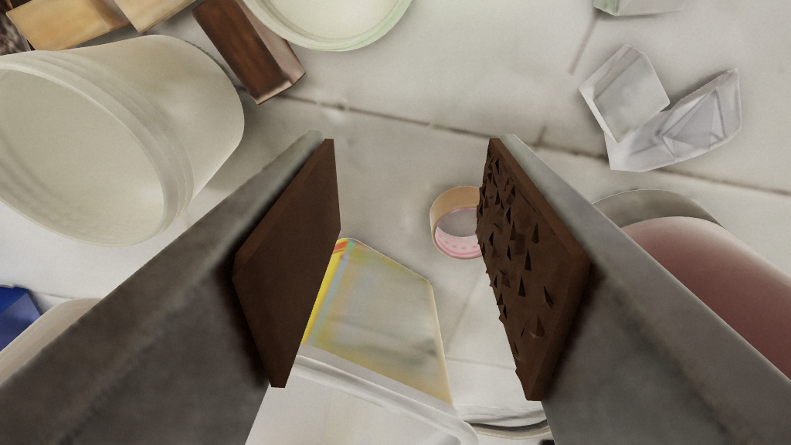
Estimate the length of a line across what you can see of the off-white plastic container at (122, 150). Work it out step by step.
Actual span ~ 6.3 cm
Edge pixels: (122, 40), (122, 247)
Span in pixels = 247 - 40 = 207 px
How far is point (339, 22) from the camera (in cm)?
12.0
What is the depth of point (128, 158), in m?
0.137
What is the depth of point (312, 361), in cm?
10.7
